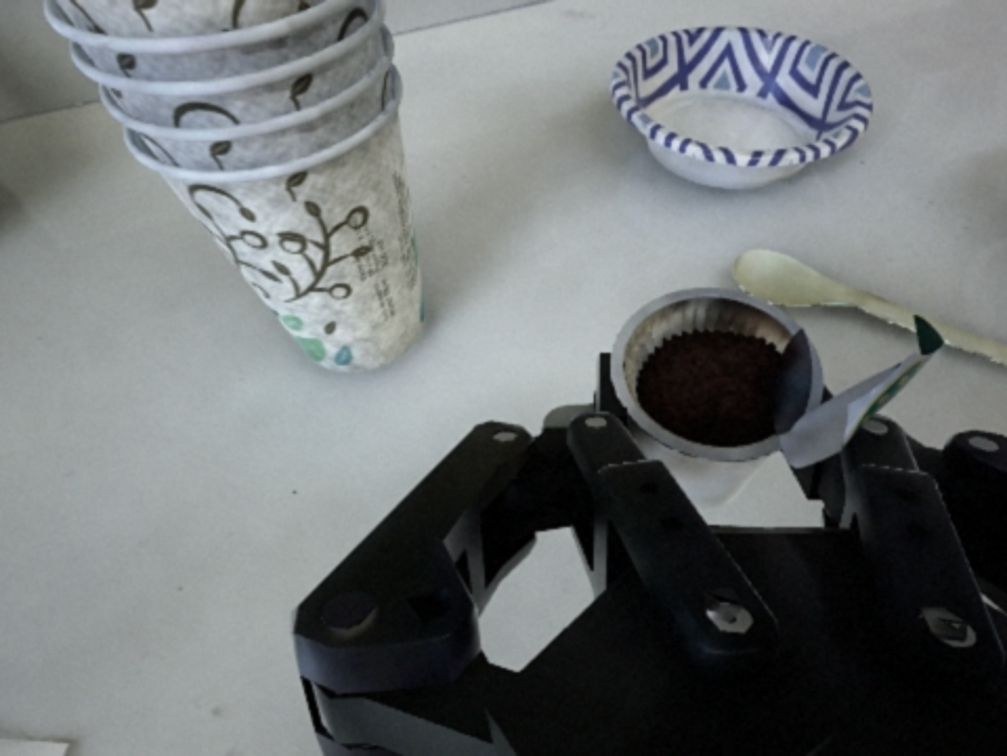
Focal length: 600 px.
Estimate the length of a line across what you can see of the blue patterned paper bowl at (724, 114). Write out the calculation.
Actual size: about 14.2 cm
Edges: (617, 108), (872, 108)
Apparent size = 872 - 617 = 255 px
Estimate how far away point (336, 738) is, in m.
0.079
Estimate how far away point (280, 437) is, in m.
0.253
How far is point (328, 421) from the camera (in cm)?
25.8
